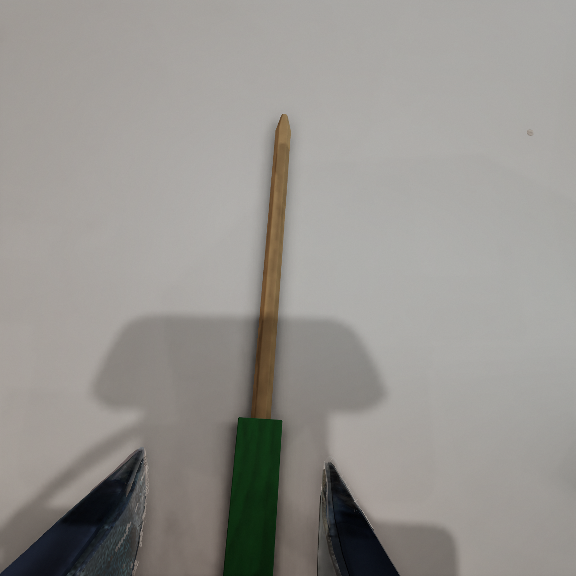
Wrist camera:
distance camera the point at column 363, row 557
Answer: The point at column 363, row 557 sits about 7.7 cm away.
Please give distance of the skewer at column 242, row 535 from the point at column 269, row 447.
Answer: About 2.2 cm, straight-line.
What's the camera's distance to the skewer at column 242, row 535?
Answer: Maybe 11.3 cm.
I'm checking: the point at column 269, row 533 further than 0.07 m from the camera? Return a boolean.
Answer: True
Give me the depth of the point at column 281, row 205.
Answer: 14.9 cm, roughly.
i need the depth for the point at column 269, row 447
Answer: Close to 12.1 cm.
